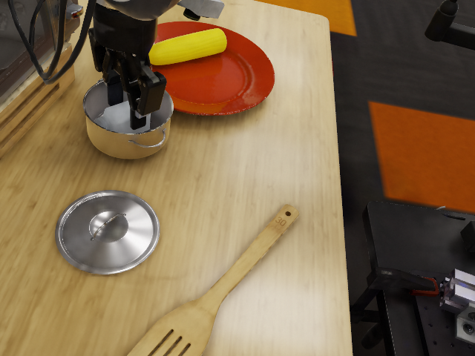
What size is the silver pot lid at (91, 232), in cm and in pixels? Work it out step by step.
Physical size: about 12.2 cm
Endpoints: (54, 232), (160, 232)
Size in pixels = 160 - 54 = 106 px
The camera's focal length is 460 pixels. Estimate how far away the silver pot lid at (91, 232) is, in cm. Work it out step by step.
Depth = focal length * physical size / size in pixels = 460 * 12.2 / 106 = 52.9 cm
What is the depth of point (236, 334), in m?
0.500
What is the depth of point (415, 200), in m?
1.843
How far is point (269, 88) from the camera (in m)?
0.759
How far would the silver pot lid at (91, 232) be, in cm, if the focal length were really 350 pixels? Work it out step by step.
Depth = focal length * physical size / size in pixels = 350 * 12.2 / 106 = 40.3 cm
